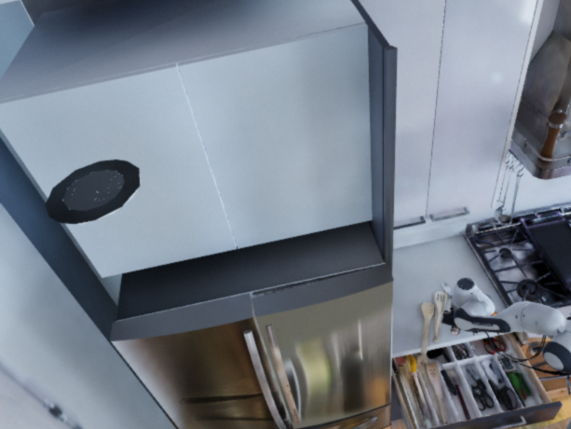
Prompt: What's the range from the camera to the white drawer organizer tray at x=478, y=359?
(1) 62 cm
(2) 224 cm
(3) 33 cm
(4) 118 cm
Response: 2

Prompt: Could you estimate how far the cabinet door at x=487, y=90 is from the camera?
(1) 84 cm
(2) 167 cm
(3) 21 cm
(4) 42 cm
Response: 2

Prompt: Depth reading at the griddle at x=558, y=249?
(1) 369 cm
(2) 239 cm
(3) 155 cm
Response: 2

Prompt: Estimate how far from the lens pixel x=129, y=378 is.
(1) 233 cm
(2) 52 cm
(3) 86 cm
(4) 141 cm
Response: 1

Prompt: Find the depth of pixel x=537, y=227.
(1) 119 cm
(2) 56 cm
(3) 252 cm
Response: 3

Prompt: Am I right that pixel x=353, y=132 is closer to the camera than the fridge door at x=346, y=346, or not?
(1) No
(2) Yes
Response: 2

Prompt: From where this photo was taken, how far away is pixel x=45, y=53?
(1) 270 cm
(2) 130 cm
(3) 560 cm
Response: 2

